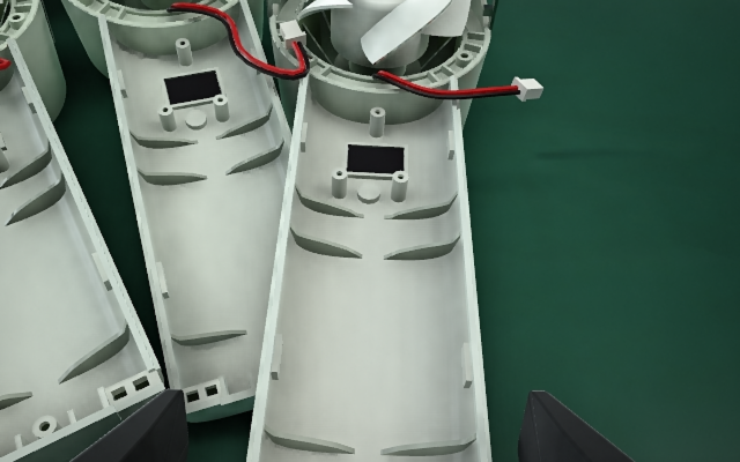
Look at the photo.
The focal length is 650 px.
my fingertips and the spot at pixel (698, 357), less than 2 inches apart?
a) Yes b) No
b
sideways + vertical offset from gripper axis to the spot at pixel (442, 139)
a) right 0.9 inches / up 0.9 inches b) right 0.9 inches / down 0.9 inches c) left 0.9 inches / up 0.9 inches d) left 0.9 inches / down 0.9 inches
a
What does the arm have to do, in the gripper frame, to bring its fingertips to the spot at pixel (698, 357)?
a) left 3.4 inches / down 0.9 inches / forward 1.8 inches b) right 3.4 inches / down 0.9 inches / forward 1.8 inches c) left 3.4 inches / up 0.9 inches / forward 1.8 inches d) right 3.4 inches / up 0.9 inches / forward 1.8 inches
b
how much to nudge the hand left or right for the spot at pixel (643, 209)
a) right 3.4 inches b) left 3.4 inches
a
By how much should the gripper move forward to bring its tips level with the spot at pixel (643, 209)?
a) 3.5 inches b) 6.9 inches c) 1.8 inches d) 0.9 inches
a
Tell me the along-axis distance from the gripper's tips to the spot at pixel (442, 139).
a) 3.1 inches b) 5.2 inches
a
